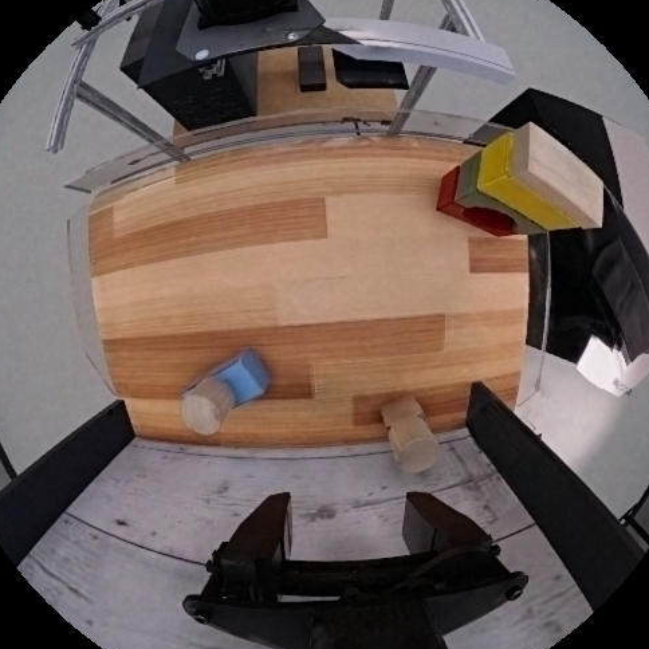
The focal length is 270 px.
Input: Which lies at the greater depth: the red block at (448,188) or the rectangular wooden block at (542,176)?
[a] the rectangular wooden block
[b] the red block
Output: [b]
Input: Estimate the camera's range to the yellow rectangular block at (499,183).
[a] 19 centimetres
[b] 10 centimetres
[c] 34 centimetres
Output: [b]
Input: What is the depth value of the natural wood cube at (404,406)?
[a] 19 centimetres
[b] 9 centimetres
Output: [a]
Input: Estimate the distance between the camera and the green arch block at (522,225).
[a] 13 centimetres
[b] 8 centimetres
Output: [a]
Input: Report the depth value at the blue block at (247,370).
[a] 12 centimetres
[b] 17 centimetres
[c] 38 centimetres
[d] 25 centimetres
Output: [b]
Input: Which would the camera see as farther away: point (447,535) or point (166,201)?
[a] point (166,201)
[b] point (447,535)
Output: [a]
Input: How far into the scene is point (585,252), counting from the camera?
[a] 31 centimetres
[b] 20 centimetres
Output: [b]
